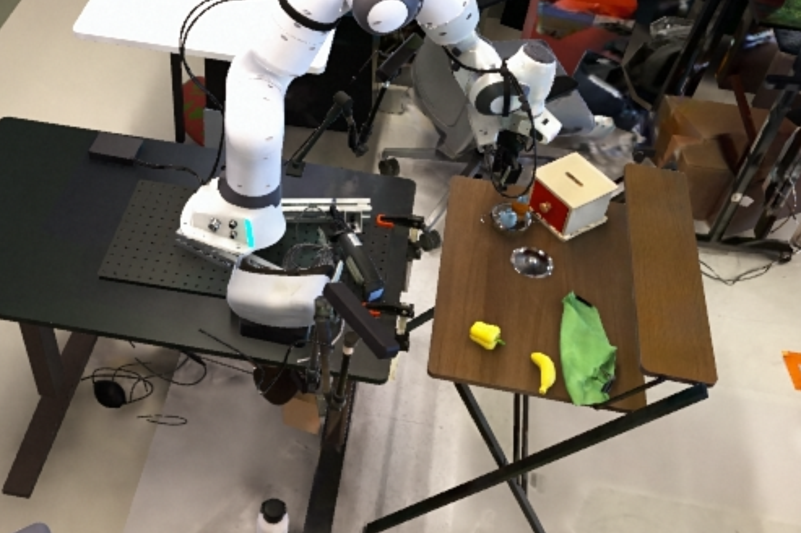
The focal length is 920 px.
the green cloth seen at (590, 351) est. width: 0.4 ft.
